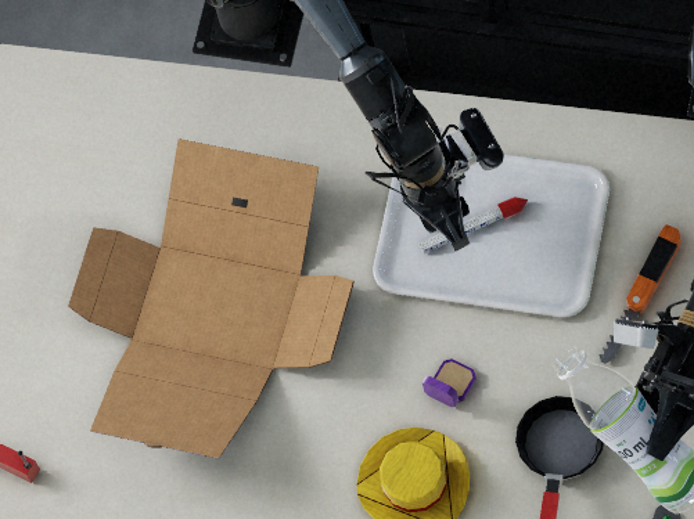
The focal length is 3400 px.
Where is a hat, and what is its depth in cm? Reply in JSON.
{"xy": [434, 468], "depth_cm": 390.0}
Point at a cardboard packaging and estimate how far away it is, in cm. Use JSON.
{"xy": [205, 281], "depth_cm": 404.8}
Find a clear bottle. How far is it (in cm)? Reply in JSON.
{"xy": [614, 406], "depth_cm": 372.0}
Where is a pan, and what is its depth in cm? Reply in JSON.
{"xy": [561, 432], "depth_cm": 394.7}
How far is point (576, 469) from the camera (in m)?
3.93
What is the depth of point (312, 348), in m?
3.98
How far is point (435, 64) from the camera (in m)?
4.64
